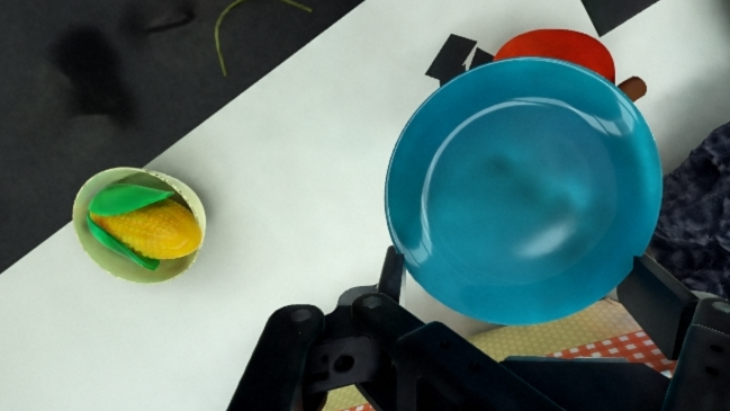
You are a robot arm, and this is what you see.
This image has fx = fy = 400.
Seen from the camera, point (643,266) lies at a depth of 5.0 in.
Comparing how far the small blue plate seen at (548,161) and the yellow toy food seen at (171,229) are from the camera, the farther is the yellow toy food.
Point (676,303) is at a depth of 4.4 in.
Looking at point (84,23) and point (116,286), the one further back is point (84,23).
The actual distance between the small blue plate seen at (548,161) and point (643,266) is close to 1.9 in.
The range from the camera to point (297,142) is 11.6 in.
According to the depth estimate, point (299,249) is 12.6 in from the camera.
